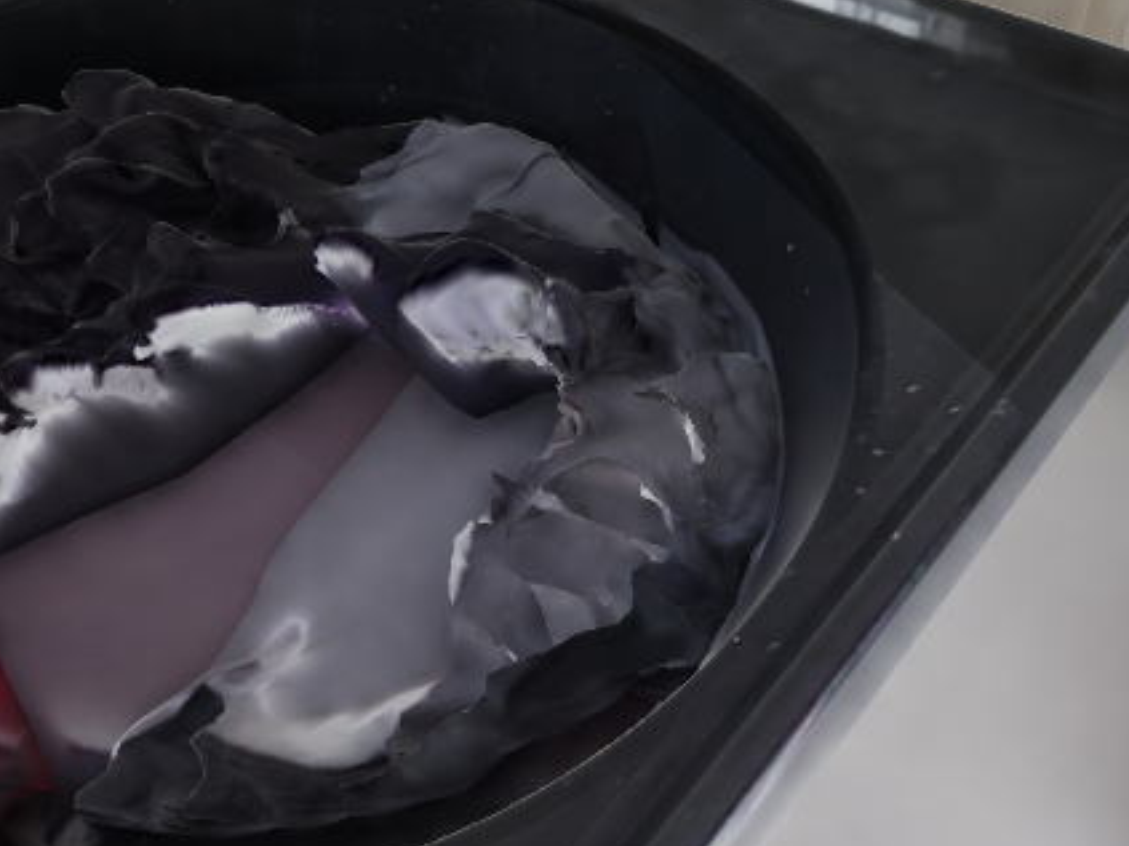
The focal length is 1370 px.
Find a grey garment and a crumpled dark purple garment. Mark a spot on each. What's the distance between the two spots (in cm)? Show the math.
Grey garment: at (513, 615), depth ≈ 47.6 cm
Crumpled dark purple garment: at (495, 305), depth ≈ 46.0 cm
Gap in the image plane ≈ 10.8 cm
Depth gap = 47.6 - 46.0 = 1.6 cm
Distance = √(gap in the image plane² + depth gap²) = √(10.8² + 1.6²) = 10.9 cm
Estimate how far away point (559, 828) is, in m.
0.335
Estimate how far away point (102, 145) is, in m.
0.573
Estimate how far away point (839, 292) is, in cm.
49.1
